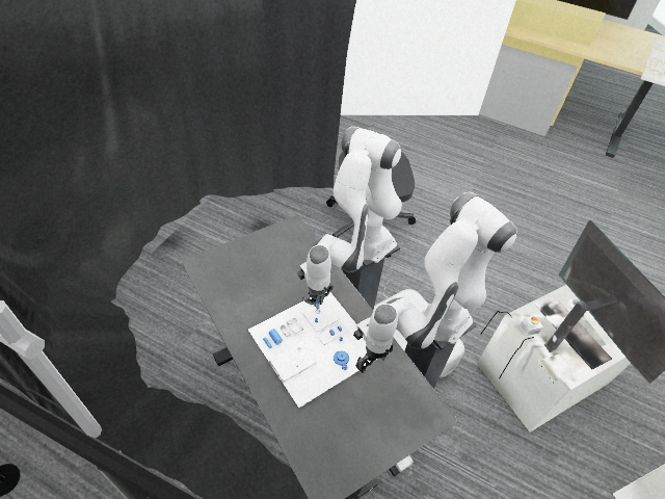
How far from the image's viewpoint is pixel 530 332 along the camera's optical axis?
2.284 metres

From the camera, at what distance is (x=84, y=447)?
476 mm

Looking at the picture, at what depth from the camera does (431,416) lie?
5.880 feet

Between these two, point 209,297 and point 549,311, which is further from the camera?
point 549,311

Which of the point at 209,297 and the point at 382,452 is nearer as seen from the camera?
the point at 382,452

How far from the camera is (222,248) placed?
224.9 cm

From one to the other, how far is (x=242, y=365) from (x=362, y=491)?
920 mm

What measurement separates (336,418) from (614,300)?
1.249 meters

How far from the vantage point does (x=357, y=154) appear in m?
1.665

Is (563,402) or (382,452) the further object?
(563,402)

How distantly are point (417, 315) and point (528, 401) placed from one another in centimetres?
124.5

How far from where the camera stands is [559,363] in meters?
2.216

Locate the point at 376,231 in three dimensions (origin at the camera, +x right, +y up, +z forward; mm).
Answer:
(191, 79, 2134)

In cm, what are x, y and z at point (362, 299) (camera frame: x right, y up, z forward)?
(12.7, -21.6, 211.1)

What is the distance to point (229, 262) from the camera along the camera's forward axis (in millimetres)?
2200

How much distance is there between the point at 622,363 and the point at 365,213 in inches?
63.39

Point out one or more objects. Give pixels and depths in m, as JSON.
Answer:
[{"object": "cabinet", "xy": [501, 363], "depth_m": 2.540}, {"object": "white task board", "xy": [299, 352], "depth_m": 1.905}, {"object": "monitor", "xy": [632, 311], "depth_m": 1.977}]

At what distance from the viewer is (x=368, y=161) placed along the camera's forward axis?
166.6 centimetres
